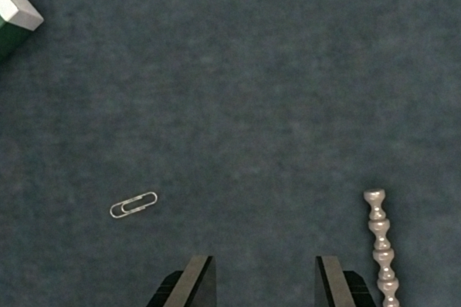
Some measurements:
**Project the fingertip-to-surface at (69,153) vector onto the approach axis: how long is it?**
Close to 4.3 in.

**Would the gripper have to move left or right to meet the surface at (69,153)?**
Looks like left.

